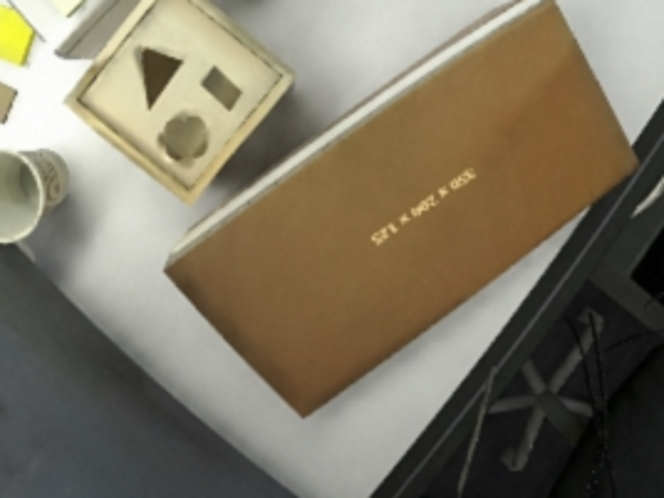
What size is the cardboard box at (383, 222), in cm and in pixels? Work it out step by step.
Physical size ≈ 39.9 cm
Edges: (224, 339), (591, 72)
Apparent size = √((591 - 224)² + (339 - 72)²) = 454 px
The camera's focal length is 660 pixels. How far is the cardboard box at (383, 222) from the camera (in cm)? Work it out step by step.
Distance from the camera = focal length · physical size / apparent size = 660 · 39.9 / 454 = 58.0 cm
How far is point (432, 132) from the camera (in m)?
0.54
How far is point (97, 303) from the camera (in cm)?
63.4
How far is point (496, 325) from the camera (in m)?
0.75
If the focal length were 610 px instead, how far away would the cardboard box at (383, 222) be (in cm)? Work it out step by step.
Distance from the camera = focal length · physical size / apparent size = 610 · 39.9 / 454 = 53.6 cm
